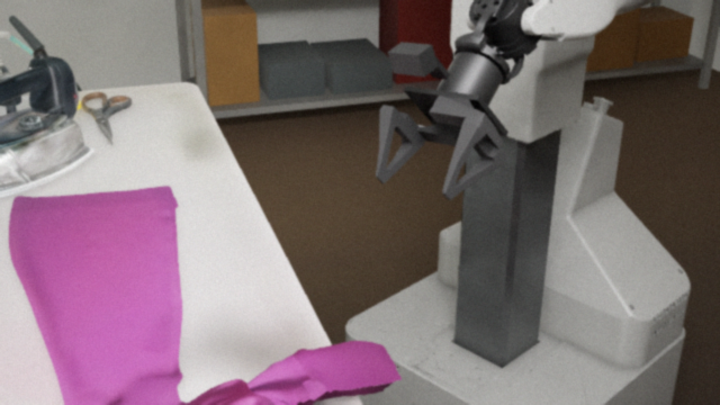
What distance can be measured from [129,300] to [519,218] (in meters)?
0.787

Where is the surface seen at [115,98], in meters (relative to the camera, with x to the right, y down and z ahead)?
(-0.407, -0.173, 1.567)

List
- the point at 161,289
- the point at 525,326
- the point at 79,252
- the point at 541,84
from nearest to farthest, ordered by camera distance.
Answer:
1. the point at 161,289
2. the point at 79,252
3. the point at 541,84
4. the point at 525,326

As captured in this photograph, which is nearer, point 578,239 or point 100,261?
point 100,261

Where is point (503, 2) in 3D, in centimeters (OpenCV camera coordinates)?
(15.2, -21.1, 99.9)

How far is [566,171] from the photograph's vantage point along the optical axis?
1.774 metres

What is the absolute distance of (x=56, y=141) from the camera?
4.295 ft

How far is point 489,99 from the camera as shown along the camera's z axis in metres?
0.997

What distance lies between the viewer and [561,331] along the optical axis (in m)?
1.799

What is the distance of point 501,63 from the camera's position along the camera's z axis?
3.257 ft

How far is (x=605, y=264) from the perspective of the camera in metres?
1.729

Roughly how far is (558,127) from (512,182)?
118 millimetres

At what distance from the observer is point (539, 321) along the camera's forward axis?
177.8cm

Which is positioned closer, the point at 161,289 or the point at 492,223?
the point at 161,289

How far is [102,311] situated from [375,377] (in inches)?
12.57

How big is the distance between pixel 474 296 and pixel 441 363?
13.9 centimetres

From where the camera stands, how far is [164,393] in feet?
2.858
